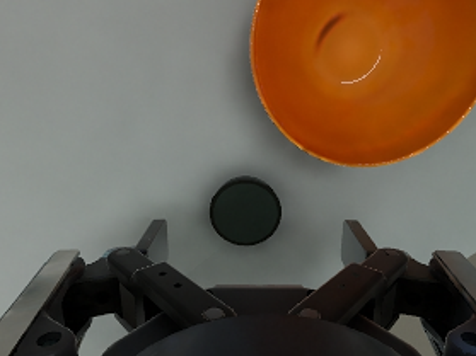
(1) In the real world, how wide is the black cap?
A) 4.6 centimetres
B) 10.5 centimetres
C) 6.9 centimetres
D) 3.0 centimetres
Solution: A
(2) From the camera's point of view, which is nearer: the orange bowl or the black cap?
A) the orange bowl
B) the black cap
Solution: A
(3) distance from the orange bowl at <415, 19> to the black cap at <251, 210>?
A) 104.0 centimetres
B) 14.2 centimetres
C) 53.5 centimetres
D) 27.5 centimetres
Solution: B
